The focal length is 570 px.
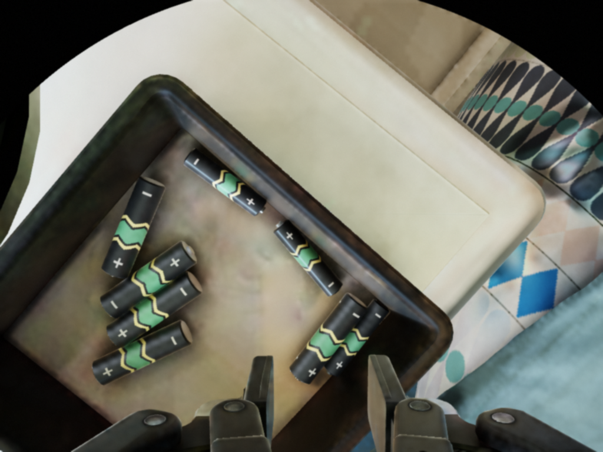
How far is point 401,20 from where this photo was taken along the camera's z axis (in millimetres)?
436

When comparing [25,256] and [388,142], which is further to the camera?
[388,142]

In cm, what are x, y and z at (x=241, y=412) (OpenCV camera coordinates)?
(-1.4, 4.4, 13.4)

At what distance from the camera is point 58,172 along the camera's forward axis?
0.307 meters

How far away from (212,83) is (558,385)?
8.91 inches

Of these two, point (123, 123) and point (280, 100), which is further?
point (280, 100)

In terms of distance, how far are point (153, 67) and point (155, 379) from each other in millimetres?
158

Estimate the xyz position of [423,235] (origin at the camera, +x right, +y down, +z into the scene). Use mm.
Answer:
(65, 5, 306)

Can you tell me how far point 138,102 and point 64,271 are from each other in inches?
3.92

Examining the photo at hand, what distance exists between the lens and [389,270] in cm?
24.2

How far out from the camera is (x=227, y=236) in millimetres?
278

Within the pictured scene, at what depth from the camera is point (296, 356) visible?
28.7cm

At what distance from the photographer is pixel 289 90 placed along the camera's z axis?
0.959 feet

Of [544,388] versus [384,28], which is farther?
[384,28]

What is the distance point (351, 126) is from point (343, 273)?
0.076m

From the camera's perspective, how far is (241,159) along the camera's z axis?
0.775 feet

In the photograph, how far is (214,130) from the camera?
232mm
